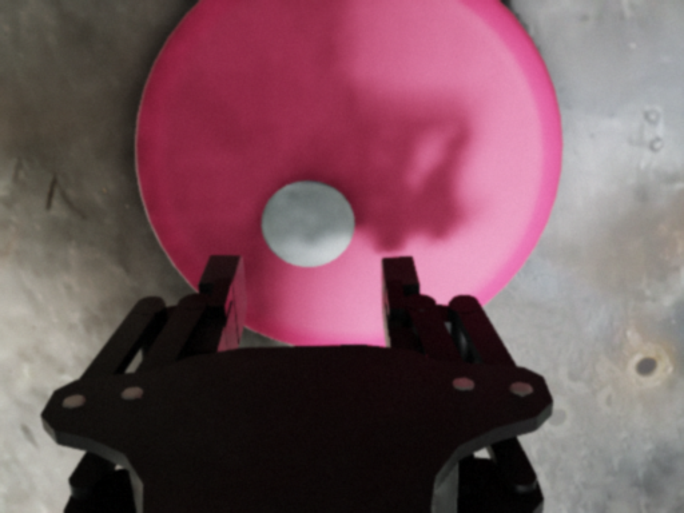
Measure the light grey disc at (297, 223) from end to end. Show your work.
Actual size ≈ 2.7 cm
Edge pixels: (261, 223), (355, 223)
Size in pixels = 355 − 261 = 94 px
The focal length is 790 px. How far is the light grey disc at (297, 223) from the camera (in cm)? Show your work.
Depth = focal length × actual size ÷ size in pixels = 790 × 2.7 ÷ 94 = 22.7 cm
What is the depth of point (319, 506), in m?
0.116
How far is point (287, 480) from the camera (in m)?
0.121
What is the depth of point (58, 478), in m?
0.287
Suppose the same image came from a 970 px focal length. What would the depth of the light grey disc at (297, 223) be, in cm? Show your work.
Depth = focal length × actual size ÷ size in pixels = 970 × 2.7 ÷ 94 = 27.9 cm
